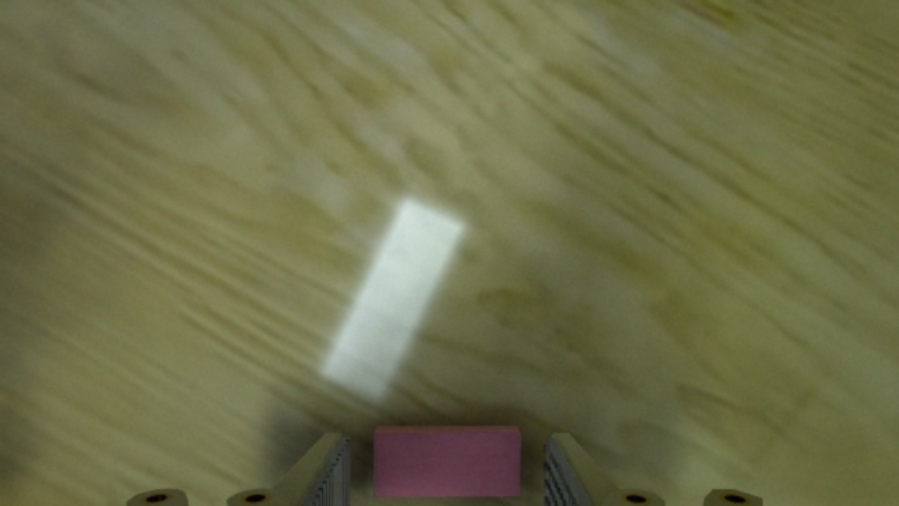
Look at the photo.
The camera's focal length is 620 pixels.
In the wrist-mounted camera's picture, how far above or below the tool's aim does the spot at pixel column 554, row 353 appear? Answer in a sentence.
In the eye-in-hand camera, the up/down gap between the gripper's aim and the spot at pixel column 554, row 353 is 34 mm up.
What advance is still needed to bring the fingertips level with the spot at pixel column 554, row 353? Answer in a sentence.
The axial distance from the jaws to the spot at pixel column 554, row 353 is 9 mm.
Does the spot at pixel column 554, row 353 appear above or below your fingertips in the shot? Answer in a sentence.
The spot at pixel column 554, row 353 appears above the fingertips in the shot.
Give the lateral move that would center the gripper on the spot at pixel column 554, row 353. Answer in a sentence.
Measured left/right from the fingertips, the spot at pixel column 554, row 353 sits 35 mm to the right.
